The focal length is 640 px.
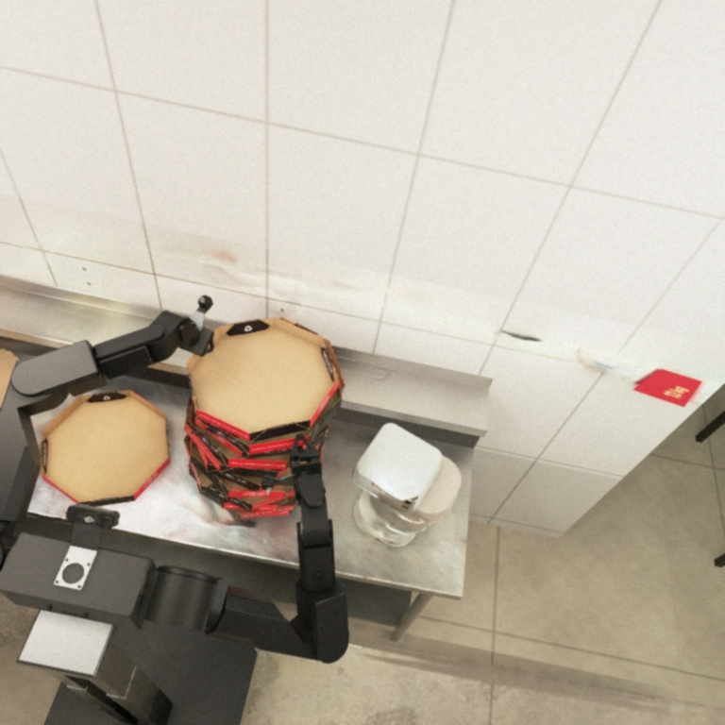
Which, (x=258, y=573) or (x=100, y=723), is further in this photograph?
(x=258, y=573)

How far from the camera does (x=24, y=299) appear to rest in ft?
6.603

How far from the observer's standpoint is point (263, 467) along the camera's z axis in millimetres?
1620

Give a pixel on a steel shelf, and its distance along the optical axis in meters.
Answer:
[426,399], 1.974 meters

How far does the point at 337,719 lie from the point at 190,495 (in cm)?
113.1

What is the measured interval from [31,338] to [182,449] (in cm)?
56.2

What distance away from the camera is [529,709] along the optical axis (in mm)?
2472

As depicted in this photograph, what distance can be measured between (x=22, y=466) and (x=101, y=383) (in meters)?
0.230

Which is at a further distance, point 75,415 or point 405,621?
point 405,621

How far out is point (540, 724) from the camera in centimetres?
244.7

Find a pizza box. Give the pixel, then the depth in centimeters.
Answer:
[116,456], 191.5 centimeters

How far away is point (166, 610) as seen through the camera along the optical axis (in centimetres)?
121.0

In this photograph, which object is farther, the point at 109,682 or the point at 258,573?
the point at 258,573

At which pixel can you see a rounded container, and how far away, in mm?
(391, 533), 1817 mm

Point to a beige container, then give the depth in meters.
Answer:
[427,514], 1.732 meters

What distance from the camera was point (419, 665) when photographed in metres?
2.513

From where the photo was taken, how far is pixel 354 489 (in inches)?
76.79

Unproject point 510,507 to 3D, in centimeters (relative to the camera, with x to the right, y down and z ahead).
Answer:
(62.1, 60.9, 271.1)

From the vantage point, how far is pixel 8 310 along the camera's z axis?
1.978 m

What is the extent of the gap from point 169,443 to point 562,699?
5.949 feet

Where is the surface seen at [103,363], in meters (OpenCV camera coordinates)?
(-0.557, 0.003, 1.385)
